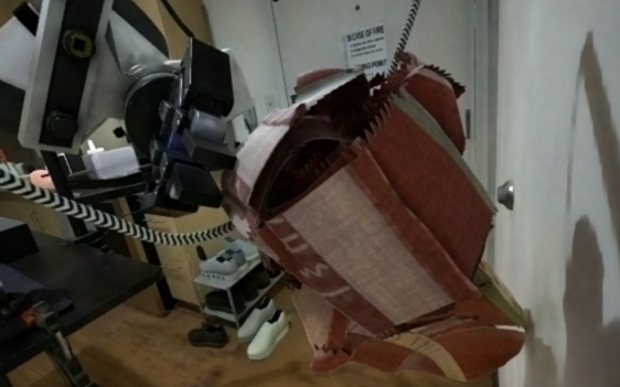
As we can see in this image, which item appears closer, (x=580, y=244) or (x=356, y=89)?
(x=356, y=89)

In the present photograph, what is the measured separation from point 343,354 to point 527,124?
0.382 m

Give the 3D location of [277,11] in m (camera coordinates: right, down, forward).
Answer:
(-0.170, -0.956, 1.561)

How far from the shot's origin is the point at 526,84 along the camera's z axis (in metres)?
0.412

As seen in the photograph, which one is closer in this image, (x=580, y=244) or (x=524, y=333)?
(x=580, y=244)

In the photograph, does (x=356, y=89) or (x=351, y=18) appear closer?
(x=356, y=89)

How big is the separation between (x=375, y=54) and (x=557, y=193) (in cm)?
134.4

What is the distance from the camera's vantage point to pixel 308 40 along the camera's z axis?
5.040 feet

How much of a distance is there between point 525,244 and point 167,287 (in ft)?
6.357

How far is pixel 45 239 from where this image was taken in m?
0.940

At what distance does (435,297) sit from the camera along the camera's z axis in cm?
12.8

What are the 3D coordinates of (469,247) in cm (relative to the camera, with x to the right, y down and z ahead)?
(7.0, 2.4, 13.3)

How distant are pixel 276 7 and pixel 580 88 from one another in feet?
5.517

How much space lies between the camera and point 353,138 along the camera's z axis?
0.151m

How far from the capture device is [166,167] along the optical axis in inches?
6.84

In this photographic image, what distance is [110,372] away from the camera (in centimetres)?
150.8

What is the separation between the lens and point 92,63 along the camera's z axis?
0.235 meters
